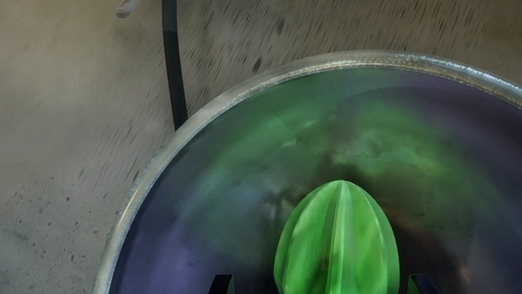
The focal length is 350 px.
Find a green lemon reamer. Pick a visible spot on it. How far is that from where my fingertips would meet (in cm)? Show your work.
Where the fingertips would meet: pixel (319, 280), depth ≈ 14.9 cm
Green lemon reamer: pixel (330, 223), depth ≈ 15.4 cm
Ahead = object depth - fingertip depth = 15.4 - 14.9 = 0.5 cm
Right of the fingertips ≈ 0.5 cm
Down from the fingertips ≈ -2.3 cm
Straight-line distance = sqrt(ahead^2 + right^2 + down^2) = sqrt(0.5^2 + 0.5^2 + (-2.3)^2) = 2.4 cm
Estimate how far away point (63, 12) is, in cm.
28.3
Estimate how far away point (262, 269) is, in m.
0.19
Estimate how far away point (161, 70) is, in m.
0.25
